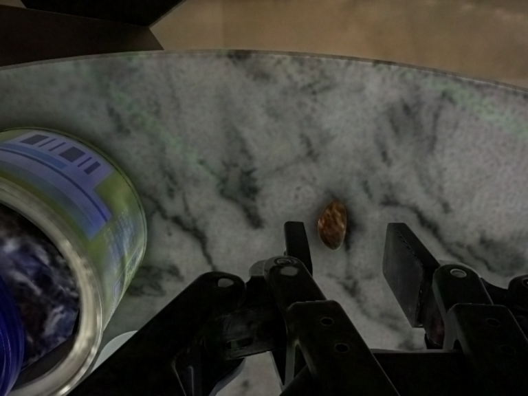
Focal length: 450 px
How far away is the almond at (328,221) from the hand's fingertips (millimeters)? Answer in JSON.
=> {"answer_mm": 13}
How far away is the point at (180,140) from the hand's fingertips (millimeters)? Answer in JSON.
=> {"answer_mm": 75}
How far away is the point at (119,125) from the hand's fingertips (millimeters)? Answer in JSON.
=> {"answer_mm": 98}
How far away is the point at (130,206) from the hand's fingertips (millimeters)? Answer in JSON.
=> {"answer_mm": 83}
